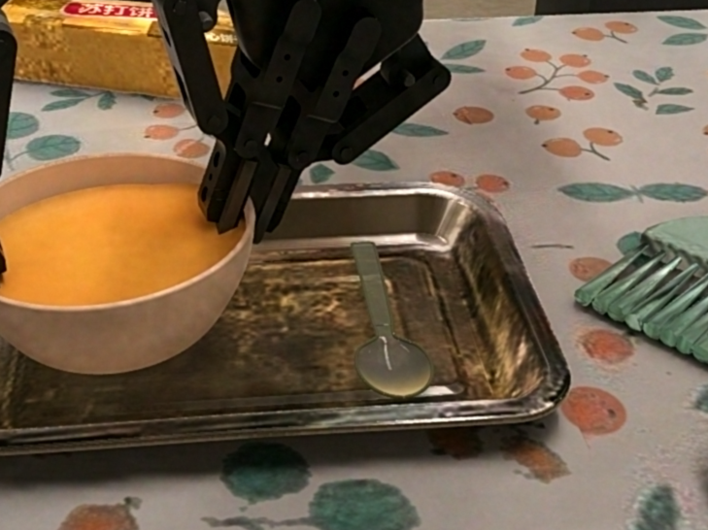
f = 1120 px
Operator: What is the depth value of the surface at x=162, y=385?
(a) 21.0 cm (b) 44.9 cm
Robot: (b) 44.9 cm
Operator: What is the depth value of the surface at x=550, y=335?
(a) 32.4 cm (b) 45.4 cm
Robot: (b) 45.4 cm
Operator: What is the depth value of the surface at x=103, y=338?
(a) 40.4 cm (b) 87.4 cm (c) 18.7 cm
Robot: (a) 40.4 cm
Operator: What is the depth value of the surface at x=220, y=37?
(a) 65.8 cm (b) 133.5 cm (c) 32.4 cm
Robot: (a) 65.8 cm
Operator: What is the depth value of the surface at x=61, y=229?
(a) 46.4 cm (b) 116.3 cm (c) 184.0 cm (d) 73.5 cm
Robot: (a) 46.4 cm
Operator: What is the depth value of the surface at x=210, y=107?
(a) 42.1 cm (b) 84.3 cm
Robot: (a) 42.1 cm
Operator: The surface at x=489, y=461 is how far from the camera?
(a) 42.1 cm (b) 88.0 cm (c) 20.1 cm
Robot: (a) 42.1 cm
